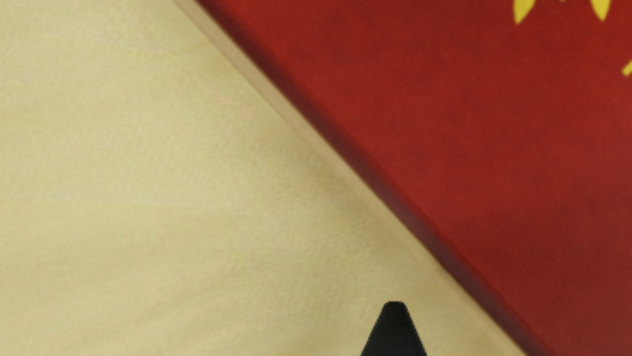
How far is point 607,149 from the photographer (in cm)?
8.9

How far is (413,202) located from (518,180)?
21mm

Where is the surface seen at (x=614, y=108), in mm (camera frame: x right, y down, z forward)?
(59, -14, 90)

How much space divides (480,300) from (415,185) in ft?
0.081

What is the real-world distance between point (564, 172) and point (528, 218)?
0.038 feet

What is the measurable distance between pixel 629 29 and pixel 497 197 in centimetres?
4.5

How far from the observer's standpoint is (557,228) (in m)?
0.088

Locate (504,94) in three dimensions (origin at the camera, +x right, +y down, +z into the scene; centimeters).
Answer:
(3.7, -1.6, 9.1)

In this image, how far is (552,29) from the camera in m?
0.092

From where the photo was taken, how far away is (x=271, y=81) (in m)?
0.096

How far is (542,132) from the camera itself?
0.296 ft

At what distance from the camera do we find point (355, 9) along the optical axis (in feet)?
0.312

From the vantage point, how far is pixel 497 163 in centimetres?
9.0

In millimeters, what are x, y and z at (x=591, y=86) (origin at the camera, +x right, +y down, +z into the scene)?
(55, -18, 90)

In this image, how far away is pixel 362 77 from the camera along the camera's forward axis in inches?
3.69

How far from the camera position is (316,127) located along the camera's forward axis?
9.4 cm

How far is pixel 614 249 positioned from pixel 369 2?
6.7 centimetres
